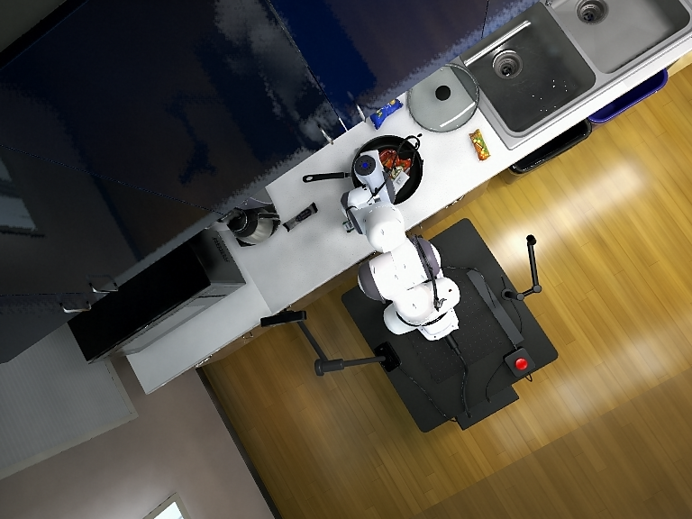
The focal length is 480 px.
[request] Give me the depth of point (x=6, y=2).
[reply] 0.53 m
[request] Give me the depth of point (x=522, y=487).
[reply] 2.56 m
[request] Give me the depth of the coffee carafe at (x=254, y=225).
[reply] 1.83 m
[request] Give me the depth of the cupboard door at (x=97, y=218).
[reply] 1.03 m
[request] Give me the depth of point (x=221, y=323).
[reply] 2.01 m
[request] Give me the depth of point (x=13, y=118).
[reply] 0.66 m
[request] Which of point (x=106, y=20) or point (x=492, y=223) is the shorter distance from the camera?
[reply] Point (x=106, y=20)
